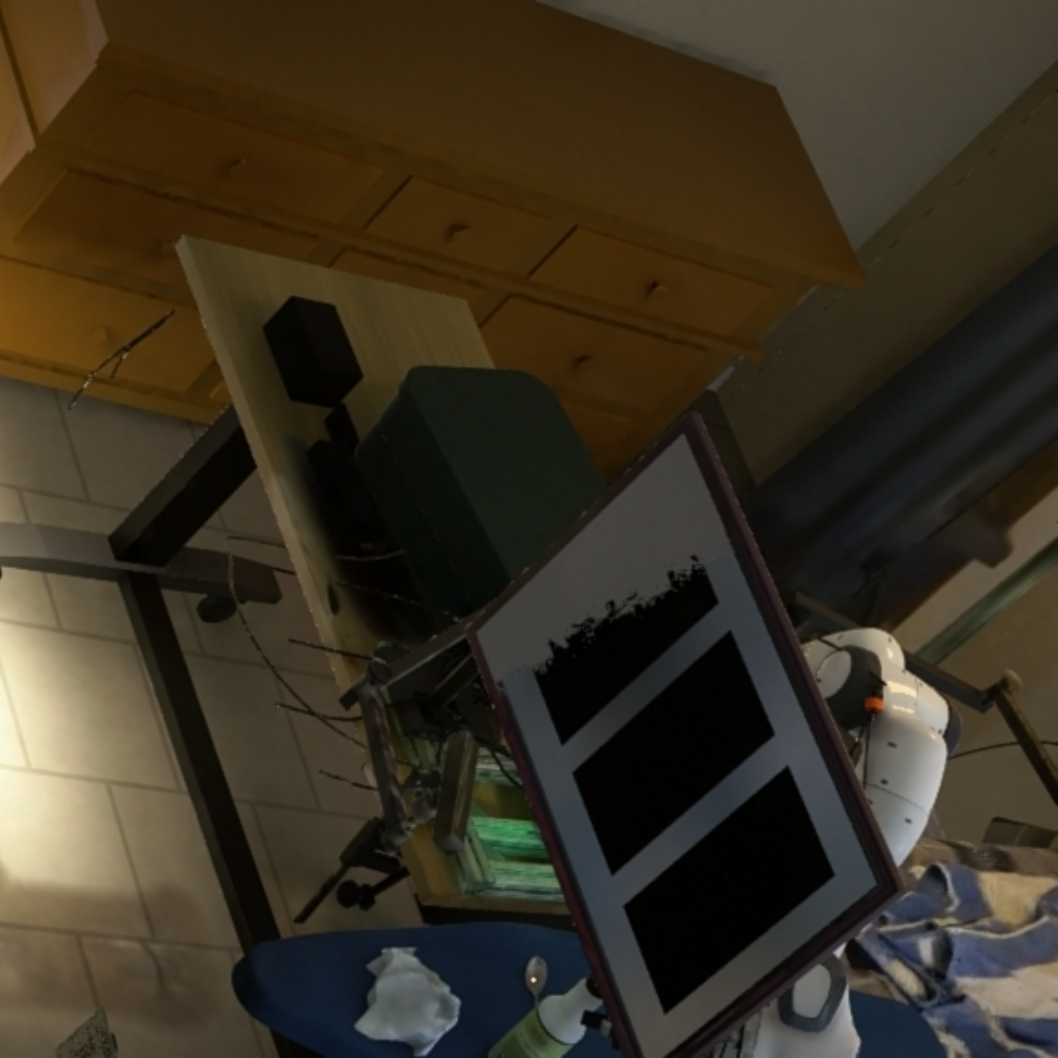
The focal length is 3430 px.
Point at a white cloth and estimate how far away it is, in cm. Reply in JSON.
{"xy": [421, 1001], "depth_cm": 437.4}
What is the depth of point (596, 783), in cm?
387.7
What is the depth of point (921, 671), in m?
5.104
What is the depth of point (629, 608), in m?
3.868
